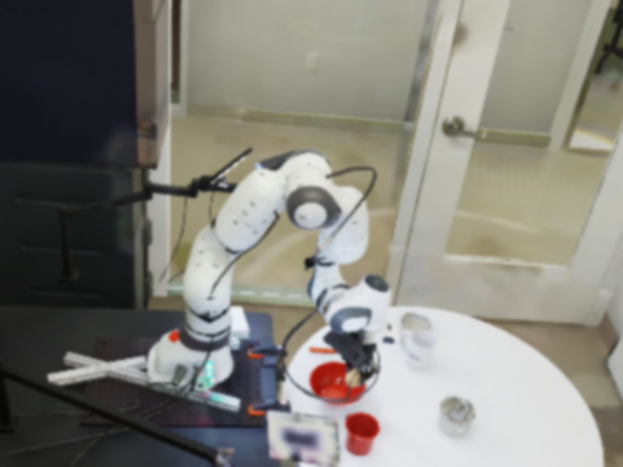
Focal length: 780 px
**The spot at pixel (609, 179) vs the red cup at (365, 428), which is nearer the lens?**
The red cup at (365, 428)

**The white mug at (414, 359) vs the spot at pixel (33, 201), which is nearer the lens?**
The white mug at (414, 359)

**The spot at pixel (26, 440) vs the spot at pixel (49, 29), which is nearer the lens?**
The spot at pixel (26, 440)

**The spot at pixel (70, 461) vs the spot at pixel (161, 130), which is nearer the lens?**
The spot at pixel (70, 461)

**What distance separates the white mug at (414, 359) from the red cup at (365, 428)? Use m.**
0.31 meters

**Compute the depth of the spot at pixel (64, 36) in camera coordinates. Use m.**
2.48 meters

